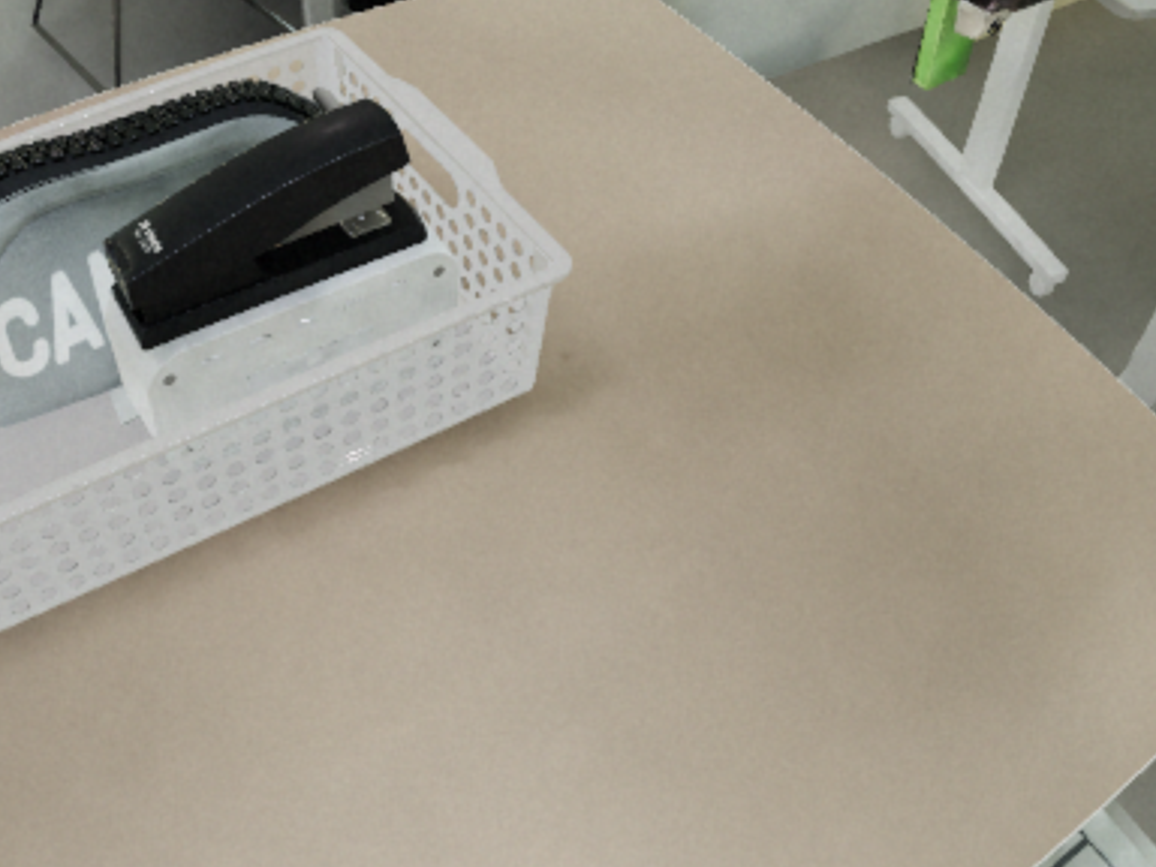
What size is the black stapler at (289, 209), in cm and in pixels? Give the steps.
True span ≈ 11.5 cm
Edges: (114, 279), (408, 163)
Span in the image = √((408 - 114)² + (279 - 163)²) = 316 px
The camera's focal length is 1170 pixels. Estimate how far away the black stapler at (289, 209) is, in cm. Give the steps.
Distance = focal length · true span / span in the image = 1170 · 11.5 / 316 = 42.6 cm
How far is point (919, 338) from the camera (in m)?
0.52
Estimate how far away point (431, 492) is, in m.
0.46
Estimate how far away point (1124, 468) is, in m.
0.47
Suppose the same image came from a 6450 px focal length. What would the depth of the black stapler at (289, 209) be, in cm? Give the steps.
Distance = focal length · true span / span in the image = 6450 · 11.5 / 316 = 234.7 cm
